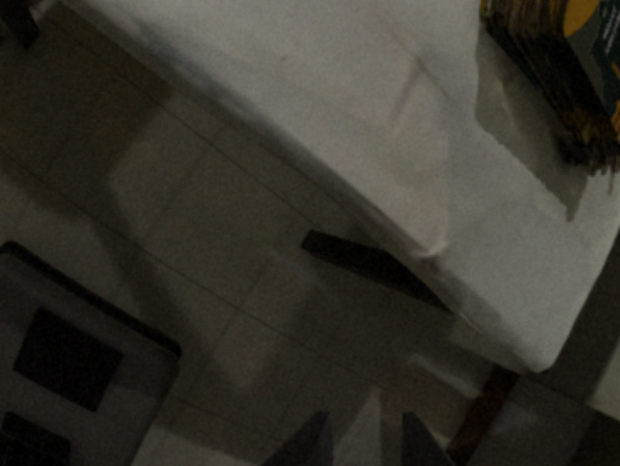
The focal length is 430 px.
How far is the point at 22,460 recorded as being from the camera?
0.597m

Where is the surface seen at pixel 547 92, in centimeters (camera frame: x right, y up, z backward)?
(23.1, 14.8, -36.5)

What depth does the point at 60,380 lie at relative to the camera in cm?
72.7

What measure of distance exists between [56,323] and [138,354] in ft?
0.595

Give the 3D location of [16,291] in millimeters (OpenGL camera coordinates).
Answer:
(-572, -92, -685)

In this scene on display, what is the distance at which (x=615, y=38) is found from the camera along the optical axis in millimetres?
316

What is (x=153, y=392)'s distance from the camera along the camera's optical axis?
82.0 centimetres

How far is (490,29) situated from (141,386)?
86.2 cm

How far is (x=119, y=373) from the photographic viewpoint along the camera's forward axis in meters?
0.786

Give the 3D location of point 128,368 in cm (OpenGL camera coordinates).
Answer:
(-38.2, -26.2, -79.3)

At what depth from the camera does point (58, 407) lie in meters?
0.733

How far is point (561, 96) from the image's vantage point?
363 mm

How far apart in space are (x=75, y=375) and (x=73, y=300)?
0.483 ft

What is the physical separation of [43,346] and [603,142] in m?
0.971

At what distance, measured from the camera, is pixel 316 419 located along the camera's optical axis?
3.28 inches

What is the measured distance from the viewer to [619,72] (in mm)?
329
